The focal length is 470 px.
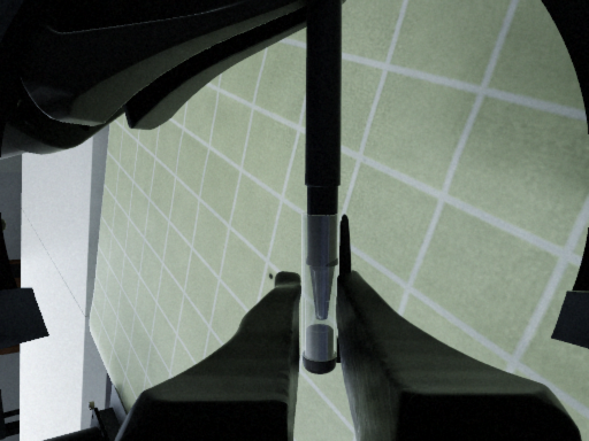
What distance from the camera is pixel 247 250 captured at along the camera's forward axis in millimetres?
288

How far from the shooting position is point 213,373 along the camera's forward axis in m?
0.072

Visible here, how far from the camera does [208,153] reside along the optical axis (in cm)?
32.7

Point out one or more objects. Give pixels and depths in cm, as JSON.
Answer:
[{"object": "black pen", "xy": [328, 35], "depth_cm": 11.4}]

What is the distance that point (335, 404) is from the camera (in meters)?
0.228

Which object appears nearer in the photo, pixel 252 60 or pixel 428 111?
pixel 428 111

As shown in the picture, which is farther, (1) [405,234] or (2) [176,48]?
(1) [405,234]

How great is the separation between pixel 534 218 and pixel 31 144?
147 millimetres

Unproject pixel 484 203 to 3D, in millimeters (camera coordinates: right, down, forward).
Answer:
(65, -6, 162)

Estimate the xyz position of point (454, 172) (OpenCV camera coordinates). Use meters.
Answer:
(0.058, -0.017, 0.171)

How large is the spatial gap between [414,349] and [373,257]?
0.123m

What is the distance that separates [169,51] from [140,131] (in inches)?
13.78

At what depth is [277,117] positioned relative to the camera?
0.849 feet

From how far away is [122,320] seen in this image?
1.622 feet

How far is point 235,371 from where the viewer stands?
73 millimetres

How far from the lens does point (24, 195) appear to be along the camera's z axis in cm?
104.2

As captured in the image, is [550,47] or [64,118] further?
[550,47]
